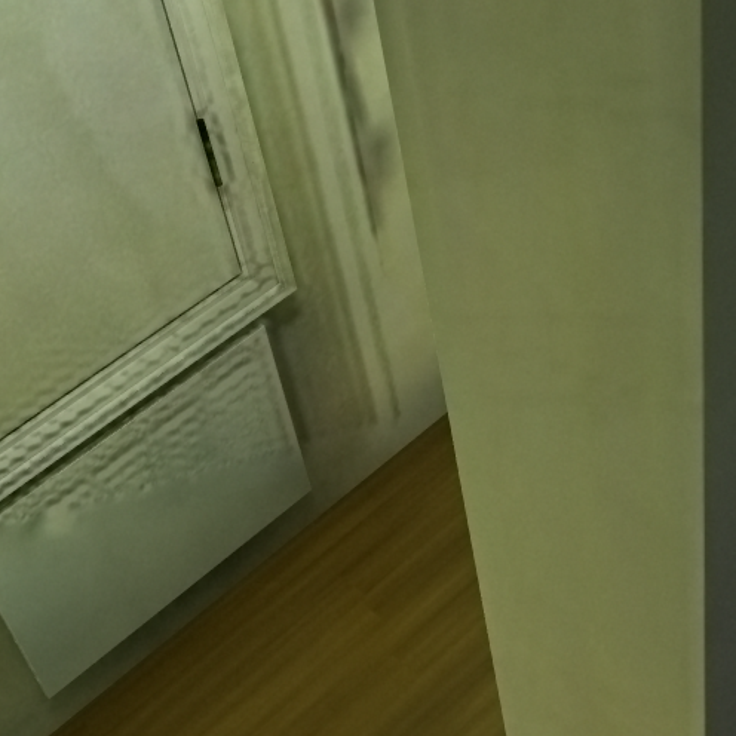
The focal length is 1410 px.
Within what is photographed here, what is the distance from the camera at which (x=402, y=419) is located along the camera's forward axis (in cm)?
235.6

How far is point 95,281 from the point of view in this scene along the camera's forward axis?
1.78 m

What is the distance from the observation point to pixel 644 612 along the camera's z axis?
50.9 cm

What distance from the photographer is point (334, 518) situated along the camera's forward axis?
7.534 feet

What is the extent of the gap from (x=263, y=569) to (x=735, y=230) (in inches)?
75.27

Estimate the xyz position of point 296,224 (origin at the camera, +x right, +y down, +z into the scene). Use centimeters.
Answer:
(-10.1, -20.0, 199.5)

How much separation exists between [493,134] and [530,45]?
3.9cm

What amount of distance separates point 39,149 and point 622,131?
1.36m

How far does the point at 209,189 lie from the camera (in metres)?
1.85

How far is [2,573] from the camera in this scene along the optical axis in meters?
1.86

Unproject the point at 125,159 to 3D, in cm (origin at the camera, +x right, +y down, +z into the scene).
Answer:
(-29.5, -25.3, 173.4)

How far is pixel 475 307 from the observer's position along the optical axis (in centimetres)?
47.7

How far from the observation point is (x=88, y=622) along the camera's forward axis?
201.4 centimetres

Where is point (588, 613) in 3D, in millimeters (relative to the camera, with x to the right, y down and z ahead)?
(85, 95, 543)

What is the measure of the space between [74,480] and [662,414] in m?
1.54

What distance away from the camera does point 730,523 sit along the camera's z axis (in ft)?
1.52

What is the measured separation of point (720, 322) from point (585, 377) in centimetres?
6.2

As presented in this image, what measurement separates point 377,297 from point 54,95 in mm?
697
